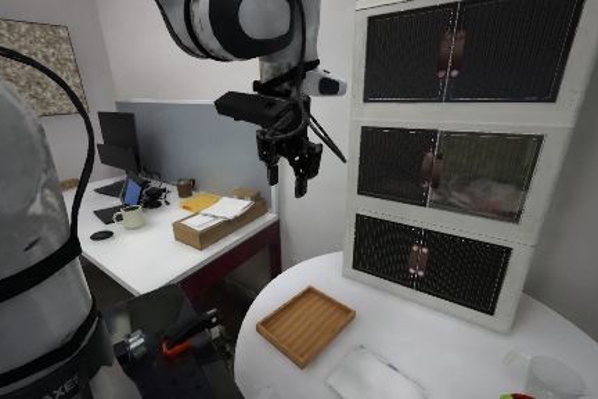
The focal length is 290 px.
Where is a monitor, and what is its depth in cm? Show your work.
Pixel: (111, 126)
Endpoints: (119, 112), (119, 168)
Size in pixels = 168 − 112 = 56 px
True size ≈ 37.0 cm
Depth = focal length × true size / size in pixels = 290 × 37.0 / 56 = 191.6 cm
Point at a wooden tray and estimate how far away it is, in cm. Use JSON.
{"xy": [306, 317], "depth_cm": 82.7}
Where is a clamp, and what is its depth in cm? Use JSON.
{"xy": [222, 345], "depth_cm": 52.7}
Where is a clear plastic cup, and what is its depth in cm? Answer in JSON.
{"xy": [543, 383], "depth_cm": 55.3}
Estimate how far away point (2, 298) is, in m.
0.198
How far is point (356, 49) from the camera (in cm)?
75.2
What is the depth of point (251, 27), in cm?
32.1
